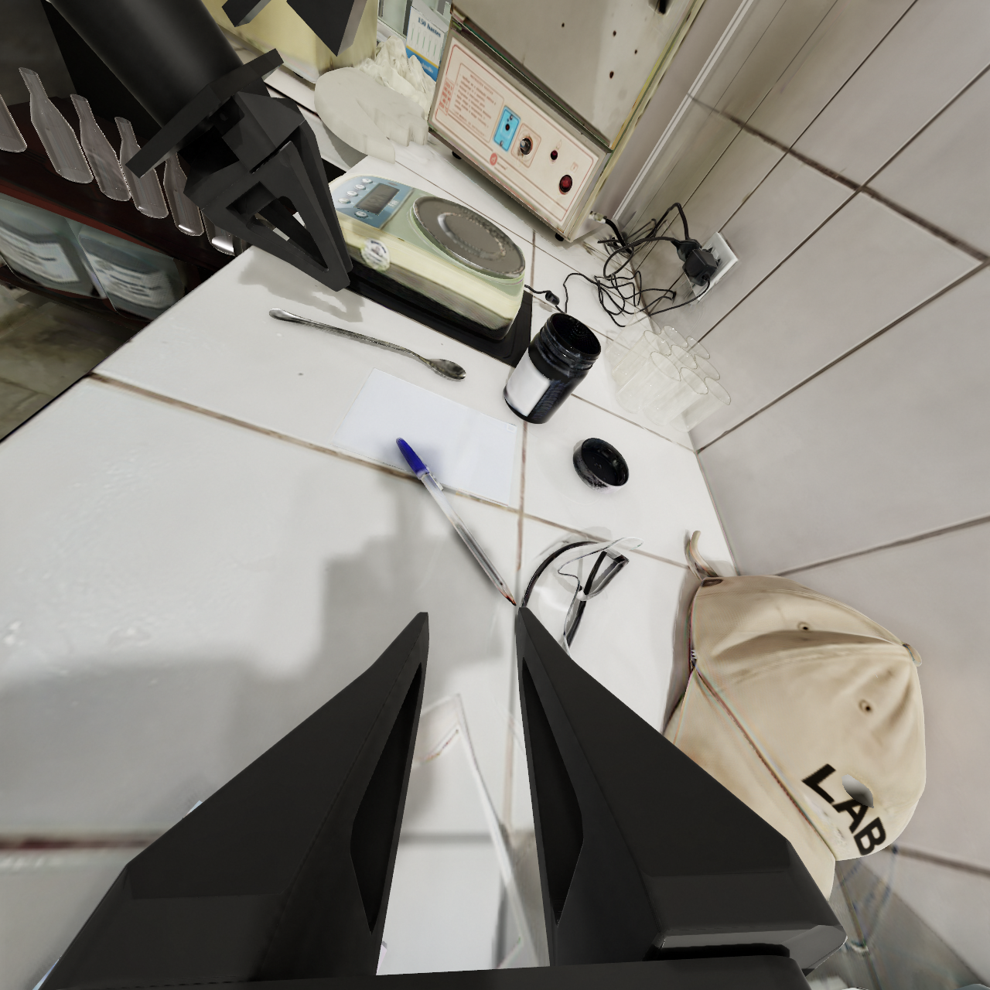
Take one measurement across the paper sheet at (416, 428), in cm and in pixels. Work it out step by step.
Real size ≈ 14.8 cm
Edges: (351, 406), (512, 462)
Apparent size = √((512 − 351)² + (462 − 406)²) = 170 px
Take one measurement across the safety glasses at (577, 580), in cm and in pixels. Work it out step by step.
Real size ≈ 5.0 cm
Edges: (544, 560), (598, 593)
Apparent size = √((598 − 544)² + (593 − 560)²) = 63 px
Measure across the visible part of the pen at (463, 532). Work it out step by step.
Real size ≈ 12.1 cm
Edges: (423, 474), (515, 605)
Apparent size = √((515 − 423)² + (605 − 474)²) = 160 px
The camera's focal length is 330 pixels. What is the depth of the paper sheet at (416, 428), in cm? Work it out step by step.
Depth = focal length × real size / apparent size = 330 × 14.8 / 170 = 28.7 cm
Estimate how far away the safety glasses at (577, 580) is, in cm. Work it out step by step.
Depth = focal length × real size / apparent size = 330 × 5.0 / 63 = 26.2 cm
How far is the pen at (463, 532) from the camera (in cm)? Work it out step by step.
Depth = focal length × real size / apparent size = 330 × 12.1 / 160 = 25.0 cm
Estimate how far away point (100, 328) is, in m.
1.07
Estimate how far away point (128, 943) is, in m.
0.03
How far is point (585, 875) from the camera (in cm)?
4.8
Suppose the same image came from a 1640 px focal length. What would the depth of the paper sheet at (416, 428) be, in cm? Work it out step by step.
Depth = focal length × real size / apparent size = 1640 × 14.8 / 170 = 142.8 cm
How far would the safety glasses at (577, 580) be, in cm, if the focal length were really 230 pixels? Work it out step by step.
Depth = focal length × real size / apparent size = 230 × 5.0 / 63 = 18.3 cm
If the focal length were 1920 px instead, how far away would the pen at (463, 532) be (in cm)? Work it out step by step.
Depth = focal length × real size / apparent size = 1920 × 12.1 / 160 = 145.2 cm
